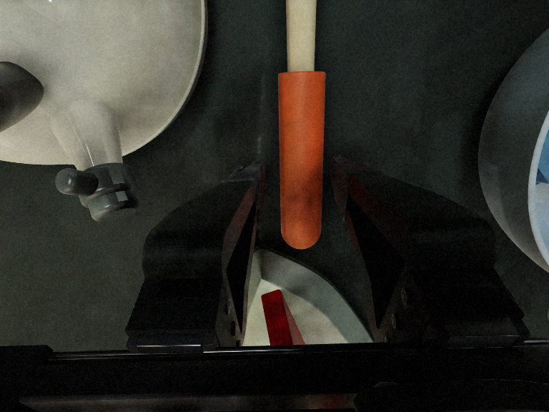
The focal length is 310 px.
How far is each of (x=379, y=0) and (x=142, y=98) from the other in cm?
10.4

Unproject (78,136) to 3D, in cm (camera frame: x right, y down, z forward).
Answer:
(-5.8, -2.0, 9.1)

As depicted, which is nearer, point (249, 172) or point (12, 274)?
point (249, 172)

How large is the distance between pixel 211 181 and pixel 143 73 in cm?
6.4

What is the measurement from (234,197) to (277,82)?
0.219 ft

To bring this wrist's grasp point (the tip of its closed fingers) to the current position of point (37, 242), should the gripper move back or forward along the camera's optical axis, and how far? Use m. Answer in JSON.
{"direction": "forward", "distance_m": 0.021}

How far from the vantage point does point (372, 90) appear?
14.0 centimetres

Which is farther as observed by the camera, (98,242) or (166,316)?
(98,242)

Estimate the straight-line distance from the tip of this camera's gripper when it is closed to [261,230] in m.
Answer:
0.041

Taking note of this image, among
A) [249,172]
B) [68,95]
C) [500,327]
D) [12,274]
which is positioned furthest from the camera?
[12,274]

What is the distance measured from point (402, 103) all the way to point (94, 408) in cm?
15.1

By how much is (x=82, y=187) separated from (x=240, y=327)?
2.60 inches

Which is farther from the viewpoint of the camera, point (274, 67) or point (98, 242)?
point (98, 242)

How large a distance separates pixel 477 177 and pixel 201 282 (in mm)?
144

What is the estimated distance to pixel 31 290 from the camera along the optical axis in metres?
0.177

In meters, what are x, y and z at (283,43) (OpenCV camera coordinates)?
(0.004, -0.070, 0.134)

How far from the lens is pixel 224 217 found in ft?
0.278

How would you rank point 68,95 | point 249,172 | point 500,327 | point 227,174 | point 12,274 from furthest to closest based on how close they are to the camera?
point 12,274
point 227,174
point 249,172
point 68,95
point 500,327

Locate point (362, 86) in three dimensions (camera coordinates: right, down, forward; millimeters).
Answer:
(39, -54, 139)

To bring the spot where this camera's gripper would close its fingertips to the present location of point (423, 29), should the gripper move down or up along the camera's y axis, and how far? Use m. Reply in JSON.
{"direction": "up", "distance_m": 0.055}

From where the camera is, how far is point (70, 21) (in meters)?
0.079

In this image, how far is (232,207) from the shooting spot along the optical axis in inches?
3.63

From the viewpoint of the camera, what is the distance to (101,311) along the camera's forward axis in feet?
0.596

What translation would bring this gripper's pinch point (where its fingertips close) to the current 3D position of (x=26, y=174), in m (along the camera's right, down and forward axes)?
(-0.136, 0.004, 0.008)

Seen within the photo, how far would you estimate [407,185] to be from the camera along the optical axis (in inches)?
3.95

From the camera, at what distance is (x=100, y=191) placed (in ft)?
0.290

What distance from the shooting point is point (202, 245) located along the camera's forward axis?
0.246ft
